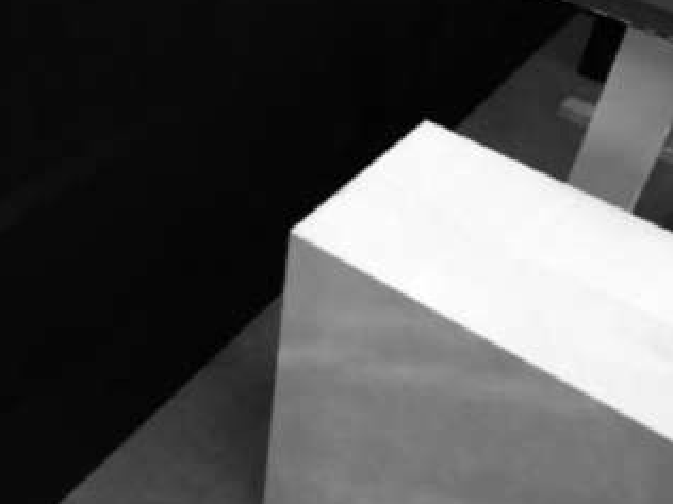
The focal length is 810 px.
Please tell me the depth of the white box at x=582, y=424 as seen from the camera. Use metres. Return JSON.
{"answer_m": 0.707}
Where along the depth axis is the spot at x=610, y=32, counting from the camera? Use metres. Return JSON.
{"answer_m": 2.213}
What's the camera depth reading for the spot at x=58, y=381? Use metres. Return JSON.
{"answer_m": 1.306}
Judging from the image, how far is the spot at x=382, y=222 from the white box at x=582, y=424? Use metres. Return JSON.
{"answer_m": 0.276}
